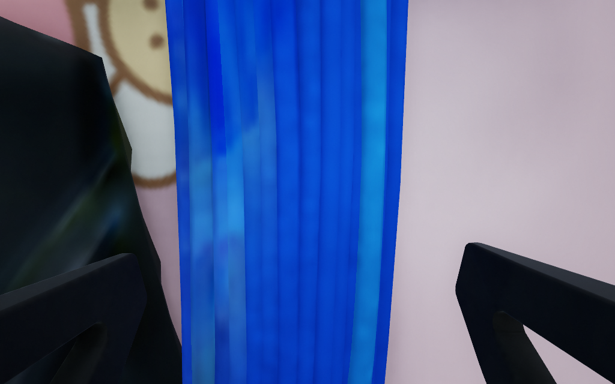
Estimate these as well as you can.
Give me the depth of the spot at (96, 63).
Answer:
8.4 centimetres
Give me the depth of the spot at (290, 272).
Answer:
6.3 centimetres
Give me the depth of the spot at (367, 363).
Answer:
6.7 centimetres
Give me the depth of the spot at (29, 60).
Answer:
7.4 centimetres
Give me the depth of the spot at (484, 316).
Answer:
6.3 centimetres
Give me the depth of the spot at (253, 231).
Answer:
6.2 centimetres
